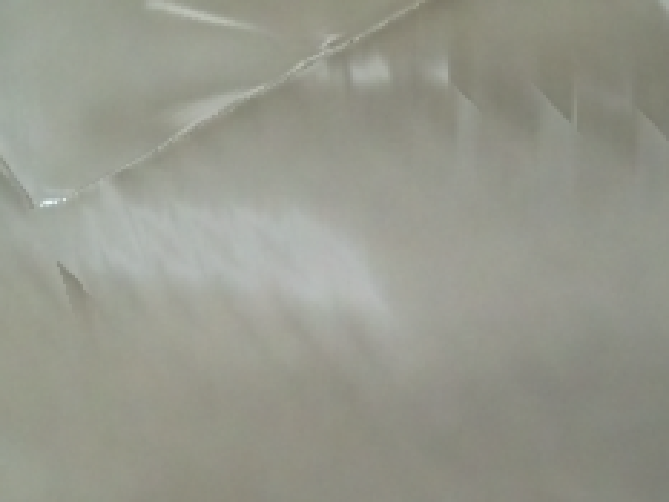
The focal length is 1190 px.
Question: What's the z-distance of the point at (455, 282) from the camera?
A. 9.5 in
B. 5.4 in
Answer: A

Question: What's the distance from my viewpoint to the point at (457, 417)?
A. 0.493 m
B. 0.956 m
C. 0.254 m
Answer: C

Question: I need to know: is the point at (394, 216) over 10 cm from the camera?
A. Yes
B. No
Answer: A

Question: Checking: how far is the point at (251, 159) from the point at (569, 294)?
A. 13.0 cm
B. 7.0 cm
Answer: B

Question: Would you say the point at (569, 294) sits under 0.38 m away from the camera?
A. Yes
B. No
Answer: A

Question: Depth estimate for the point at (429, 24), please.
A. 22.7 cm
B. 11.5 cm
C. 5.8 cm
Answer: A

